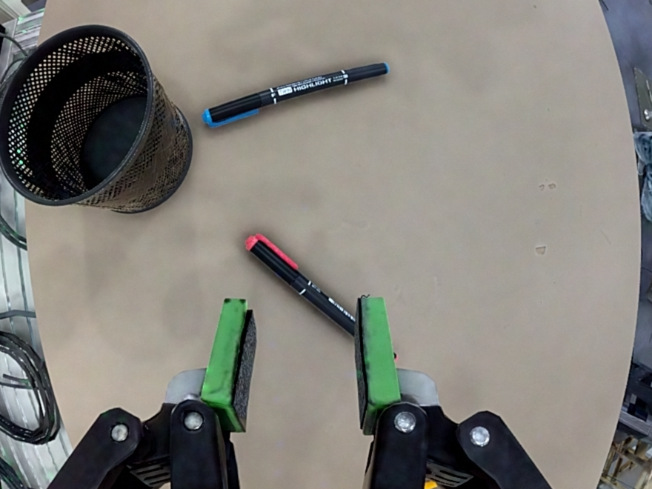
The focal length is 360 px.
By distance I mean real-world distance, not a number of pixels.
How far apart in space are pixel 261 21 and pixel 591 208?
0.339 metres

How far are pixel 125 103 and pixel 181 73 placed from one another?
43mm

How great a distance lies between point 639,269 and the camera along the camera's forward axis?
12.30 inches

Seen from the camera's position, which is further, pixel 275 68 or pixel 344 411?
pixel 344 411

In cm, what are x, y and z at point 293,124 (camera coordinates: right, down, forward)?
(-2.2, -8.0, 23.1)

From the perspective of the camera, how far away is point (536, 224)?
27.3cm

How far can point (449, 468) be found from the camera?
0.070m

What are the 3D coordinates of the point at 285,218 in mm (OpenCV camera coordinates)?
(-26, -17, 233)

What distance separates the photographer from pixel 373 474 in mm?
65

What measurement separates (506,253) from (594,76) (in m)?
0.241

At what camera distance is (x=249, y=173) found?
227mm

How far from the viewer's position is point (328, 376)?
24.4 cm

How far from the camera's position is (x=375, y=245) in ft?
0.806

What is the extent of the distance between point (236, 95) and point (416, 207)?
0.147 m

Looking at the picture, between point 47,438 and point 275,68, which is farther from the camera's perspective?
point 47,438

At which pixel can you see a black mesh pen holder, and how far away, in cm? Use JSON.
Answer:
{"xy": [130, 134], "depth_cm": 20.8}

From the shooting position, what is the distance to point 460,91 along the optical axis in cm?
25.4

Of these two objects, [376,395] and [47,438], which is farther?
[47,438]
